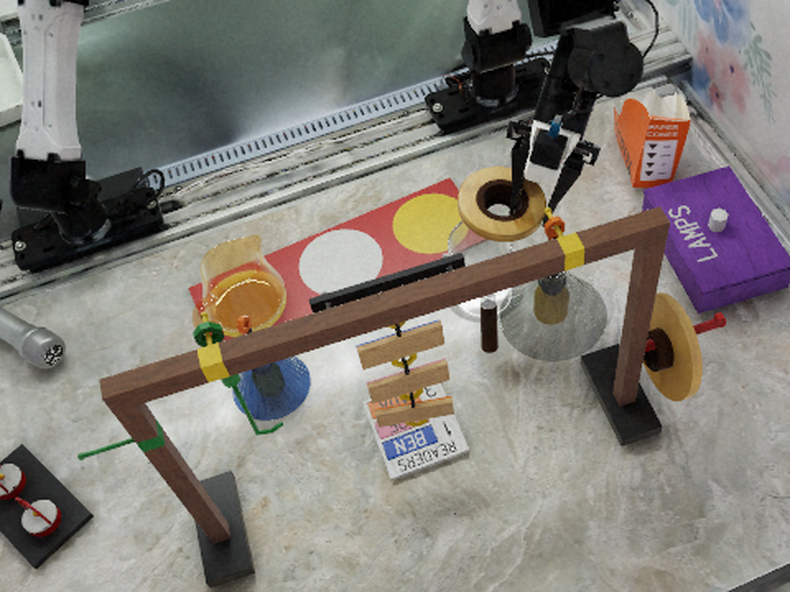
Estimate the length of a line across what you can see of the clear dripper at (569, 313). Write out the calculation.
Real size ≈ 11.0 cm
Opposite edges: (503, 334), (605, 303)
Size in the image = √((605 - 503)² + (334 - 303)²) = 107 px
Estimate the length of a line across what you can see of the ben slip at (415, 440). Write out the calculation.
Real size ≈ 6.0 cm
Opposite edges: (385, 452), (434, 433)
Size in the image = √((434 - 385)² + (452 - 433)²) = 53 px
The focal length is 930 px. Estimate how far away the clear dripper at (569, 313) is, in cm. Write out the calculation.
Distance = focal length × real size / size in the image = 930 × 11.0 / 107 = 95.6 cm
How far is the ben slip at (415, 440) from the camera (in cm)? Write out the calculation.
Distance = focal length × real size / size in the image = 930 × 6.0 / 53 = 105.3 cm
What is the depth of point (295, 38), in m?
1.524
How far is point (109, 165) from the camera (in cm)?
138.3
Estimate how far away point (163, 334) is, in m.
1.204
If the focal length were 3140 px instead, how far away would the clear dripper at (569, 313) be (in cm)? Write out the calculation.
Distance = focal length × real size / size in the image = 3140 × 11.0 / 107 = 322.8 cm
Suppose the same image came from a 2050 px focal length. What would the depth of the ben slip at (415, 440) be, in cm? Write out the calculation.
Distance = focal length × real size / size in the image = 2050 × 6.0 / 53 = 232.1 cm
